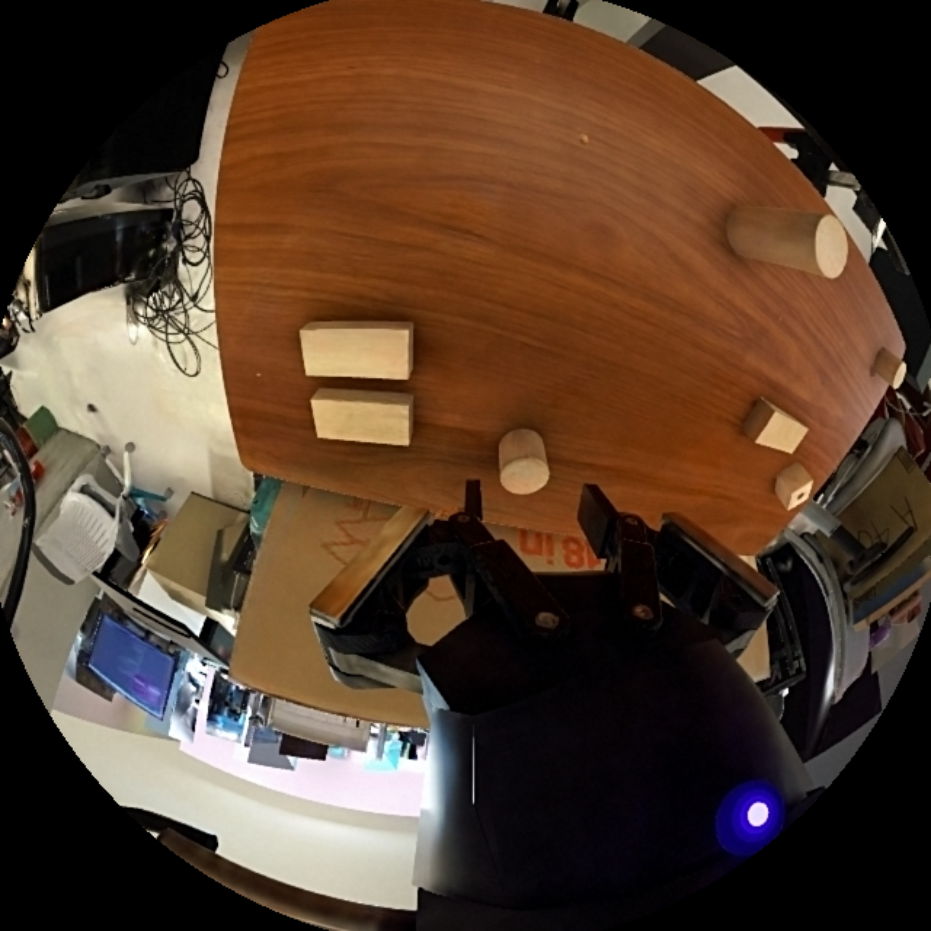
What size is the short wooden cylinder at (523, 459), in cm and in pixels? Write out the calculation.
Real size ≈ 3.9 cm
Edges: (521, 429), (526, 492)
Apparent size = √((526 - 521)² + (492 - 429)²) = 63 px
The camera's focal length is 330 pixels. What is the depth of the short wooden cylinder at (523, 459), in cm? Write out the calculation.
Distance from the camera = focal length × real size / apparent size = 330 × 3.9 / 63 = 20.4 cm
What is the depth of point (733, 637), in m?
0.07
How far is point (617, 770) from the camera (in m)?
0.03
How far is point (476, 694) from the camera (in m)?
0.06
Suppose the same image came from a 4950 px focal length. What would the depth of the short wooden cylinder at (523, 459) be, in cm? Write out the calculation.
Distance from the camera = focal length × real size / apparent size = 4950 × 3.9 / 63 = 306.4 cm
